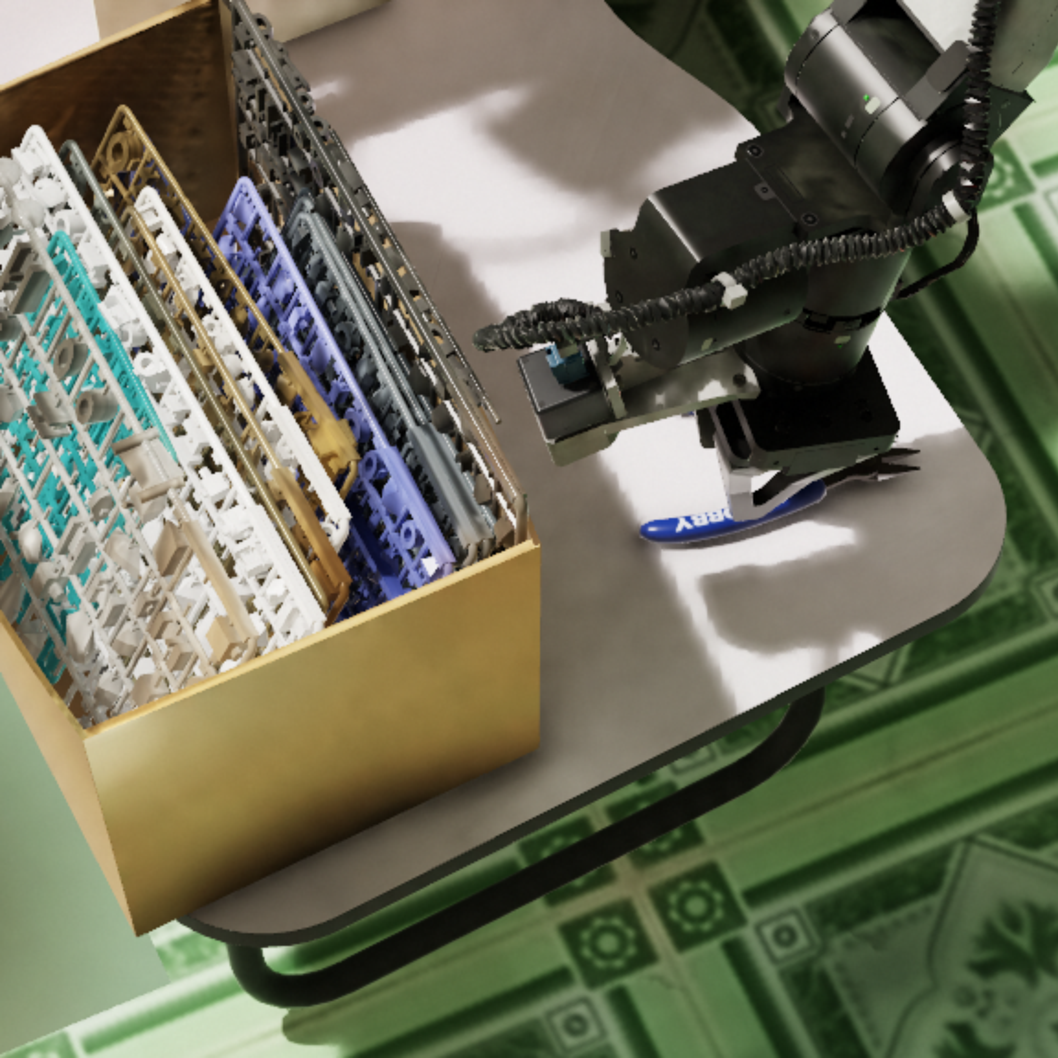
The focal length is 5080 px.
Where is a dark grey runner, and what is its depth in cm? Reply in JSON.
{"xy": [285, 158], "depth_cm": 213.0}
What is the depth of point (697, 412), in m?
2.137
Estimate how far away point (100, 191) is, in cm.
210.5
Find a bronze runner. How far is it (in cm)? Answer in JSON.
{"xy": [287, 493], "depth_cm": 203.1}
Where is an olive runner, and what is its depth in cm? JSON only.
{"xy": [160, 311], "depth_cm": 207.7}
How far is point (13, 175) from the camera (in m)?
2.099
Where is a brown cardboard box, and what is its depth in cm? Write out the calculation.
Pixel: (399, 711)
Opposite edges: (53, 776), (539, 689)
Apparent span = √((539 - 53)² + (776 - 689)²) = 494 px
Physical span ≈ 20.3 cm
Distance from the camera = focal length × physical span / apparent span = 5080 × 20.3 / 494 = 208.8 cm
